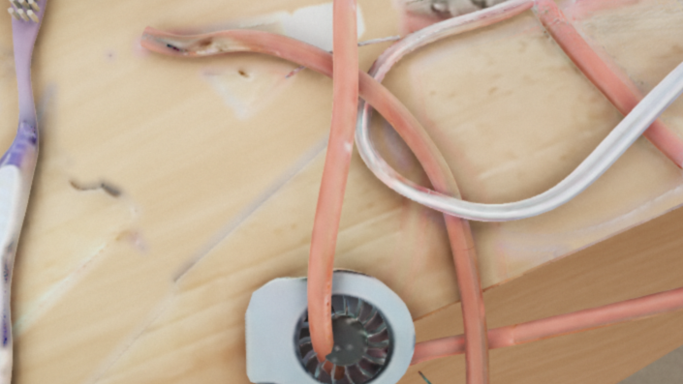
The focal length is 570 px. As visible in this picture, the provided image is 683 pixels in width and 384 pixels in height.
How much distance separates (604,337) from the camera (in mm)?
568

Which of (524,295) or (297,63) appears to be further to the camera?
(524,295)

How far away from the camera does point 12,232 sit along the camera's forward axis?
186 millimetres

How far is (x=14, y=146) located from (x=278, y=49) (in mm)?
97

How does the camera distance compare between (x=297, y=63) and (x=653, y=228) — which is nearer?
(x=297, y=63)

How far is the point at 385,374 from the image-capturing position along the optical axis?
19.6 cm

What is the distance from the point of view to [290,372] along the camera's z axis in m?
0.192

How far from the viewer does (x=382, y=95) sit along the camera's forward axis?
195mm

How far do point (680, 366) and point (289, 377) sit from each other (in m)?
1.027

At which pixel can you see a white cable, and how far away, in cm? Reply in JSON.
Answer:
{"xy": [679, 83], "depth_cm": 18.6}

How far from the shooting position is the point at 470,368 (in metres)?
0.208

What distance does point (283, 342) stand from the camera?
0.192 m

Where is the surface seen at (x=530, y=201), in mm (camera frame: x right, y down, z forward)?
(62, 3, 197)

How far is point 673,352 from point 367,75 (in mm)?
1023

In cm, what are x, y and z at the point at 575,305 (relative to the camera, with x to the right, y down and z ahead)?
(21.9, 10.7, 56.5)

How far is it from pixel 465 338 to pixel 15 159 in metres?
0.170

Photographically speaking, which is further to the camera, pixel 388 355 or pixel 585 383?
pixel 585 383

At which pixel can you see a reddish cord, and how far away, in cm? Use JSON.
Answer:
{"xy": [473, 312], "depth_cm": 20.5}

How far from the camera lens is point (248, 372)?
191 millimetres

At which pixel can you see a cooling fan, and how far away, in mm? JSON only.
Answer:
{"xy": [359, 317], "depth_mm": 205}
